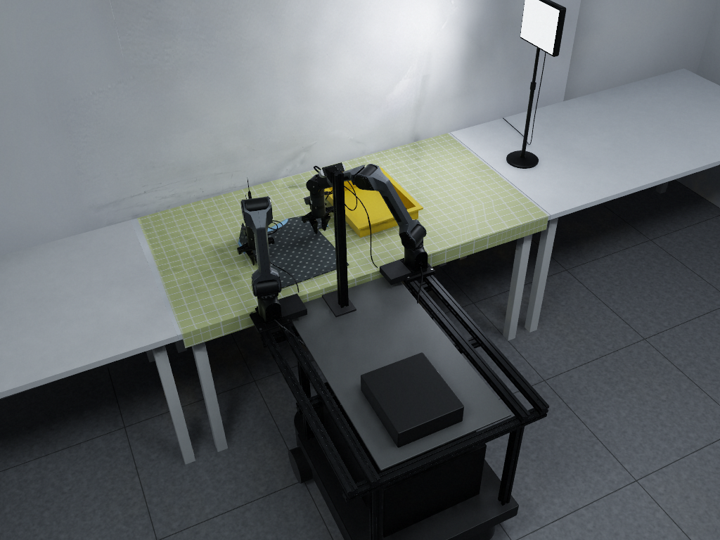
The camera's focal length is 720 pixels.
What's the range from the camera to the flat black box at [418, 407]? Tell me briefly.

Close to 7.2 ft.

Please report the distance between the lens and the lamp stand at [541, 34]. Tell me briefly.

9.7 ft from the camera.

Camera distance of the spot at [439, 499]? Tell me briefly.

Maybe 8.0 ft.

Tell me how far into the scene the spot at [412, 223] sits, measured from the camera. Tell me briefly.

Close to 8.7 ft.

